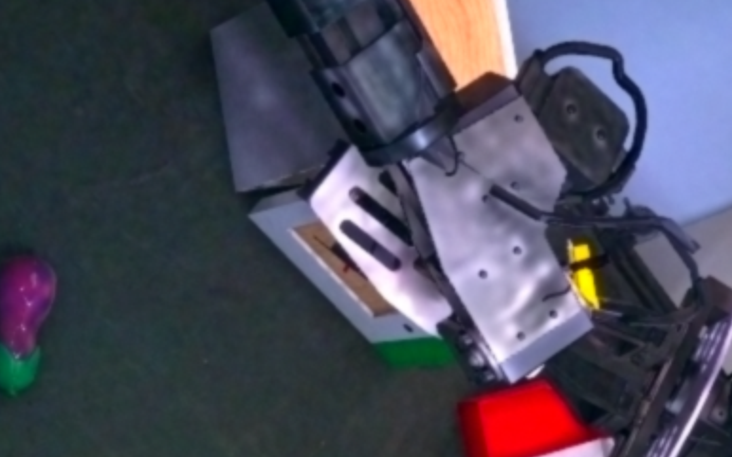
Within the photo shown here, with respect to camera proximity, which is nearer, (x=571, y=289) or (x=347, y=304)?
(x=571, y=289)

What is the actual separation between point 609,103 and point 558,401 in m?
0.43

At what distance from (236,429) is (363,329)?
4.18 inches

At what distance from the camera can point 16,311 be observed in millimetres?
1022

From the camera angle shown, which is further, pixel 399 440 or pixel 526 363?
pixel 399 440

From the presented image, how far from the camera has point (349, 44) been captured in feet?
2.25

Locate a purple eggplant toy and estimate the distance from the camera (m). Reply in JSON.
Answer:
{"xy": [10, 366], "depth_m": 1.021}

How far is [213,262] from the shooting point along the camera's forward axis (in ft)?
3.67

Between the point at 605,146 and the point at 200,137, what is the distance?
0.37 m

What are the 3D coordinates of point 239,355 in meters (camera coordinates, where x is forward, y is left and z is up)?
(1.120, 0.081, -0.081)

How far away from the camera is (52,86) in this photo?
108.1cm

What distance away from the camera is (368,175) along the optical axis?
2.704ft

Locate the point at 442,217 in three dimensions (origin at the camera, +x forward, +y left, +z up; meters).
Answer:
(0.696, -0.031, 0.005)

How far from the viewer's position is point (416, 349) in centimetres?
111.5

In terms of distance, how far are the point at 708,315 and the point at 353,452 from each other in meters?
0.26

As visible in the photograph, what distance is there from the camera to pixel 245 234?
44.52 inches

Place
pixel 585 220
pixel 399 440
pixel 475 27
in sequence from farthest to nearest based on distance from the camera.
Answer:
pixel 399 440
pixel 475 27
pixel 585 220

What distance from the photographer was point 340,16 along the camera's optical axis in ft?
2.20
